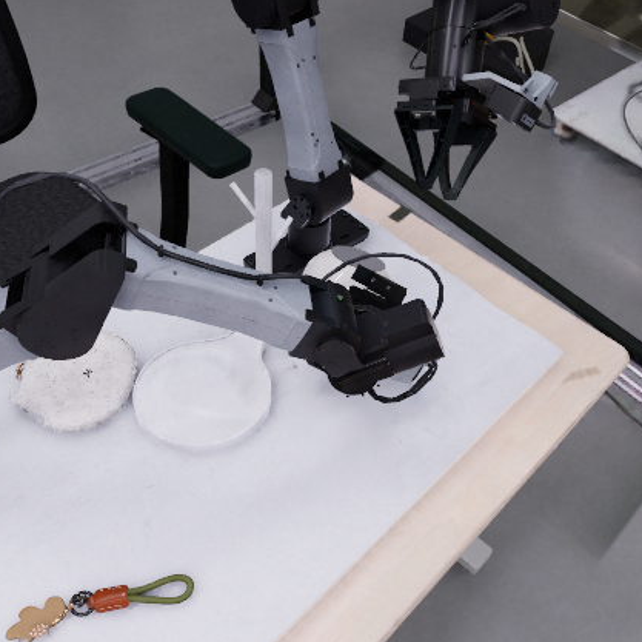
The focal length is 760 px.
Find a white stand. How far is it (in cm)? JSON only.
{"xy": [236, 388], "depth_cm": 95.9}
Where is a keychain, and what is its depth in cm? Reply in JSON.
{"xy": [119, 596], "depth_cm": 77.2}
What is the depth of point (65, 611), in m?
0.760
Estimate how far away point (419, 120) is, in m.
0.752
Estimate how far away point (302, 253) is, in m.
1.115
